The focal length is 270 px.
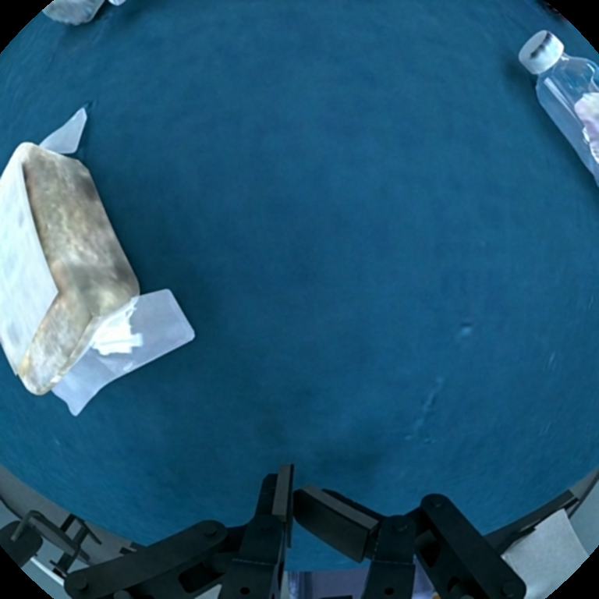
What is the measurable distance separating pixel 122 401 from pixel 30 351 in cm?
6.3

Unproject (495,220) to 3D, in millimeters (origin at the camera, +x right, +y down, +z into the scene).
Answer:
(96, -39, 102)

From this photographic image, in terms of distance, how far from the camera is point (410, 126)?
3.74 inches

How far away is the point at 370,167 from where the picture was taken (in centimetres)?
9.9

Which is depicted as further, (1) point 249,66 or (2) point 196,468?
(2) point 196,468

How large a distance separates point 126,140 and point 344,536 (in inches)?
7.66

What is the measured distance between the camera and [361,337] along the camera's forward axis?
0.371 feet

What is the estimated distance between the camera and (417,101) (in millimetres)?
92

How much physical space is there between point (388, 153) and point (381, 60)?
5.4 cm

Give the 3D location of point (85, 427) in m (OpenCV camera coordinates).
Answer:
(-0.147, 0.088, 0.127)

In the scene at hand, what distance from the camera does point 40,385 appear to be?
0.075 m

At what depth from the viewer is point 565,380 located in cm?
12.0

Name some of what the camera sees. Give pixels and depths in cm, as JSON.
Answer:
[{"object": "snack package", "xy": [70, 275], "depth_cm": 7.0}]

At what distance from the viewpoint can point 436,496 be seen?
7.1cm

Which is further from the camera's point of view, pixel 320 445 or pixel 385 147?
pixel 320 445

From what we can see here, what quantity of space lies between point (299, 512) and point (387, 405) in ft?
0.215

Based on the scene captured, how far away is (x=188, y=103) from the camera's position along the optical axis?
0.305 ft
